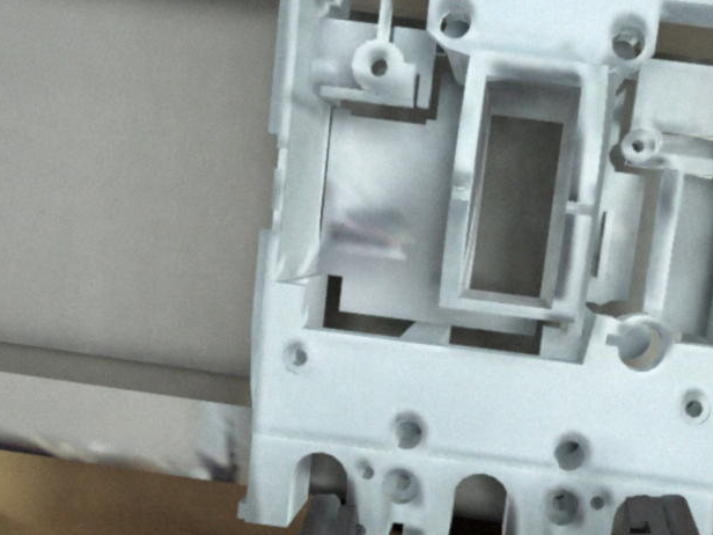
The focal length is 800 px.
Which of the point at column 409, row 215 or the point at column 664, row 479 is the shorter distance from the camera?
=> the point at column 664, row 479
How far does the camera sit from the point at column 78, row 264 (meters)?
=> 0.194 m
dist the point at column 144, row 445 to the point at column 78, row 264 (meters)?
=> 0.058 m
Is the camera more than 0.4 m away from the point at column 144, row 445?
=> no
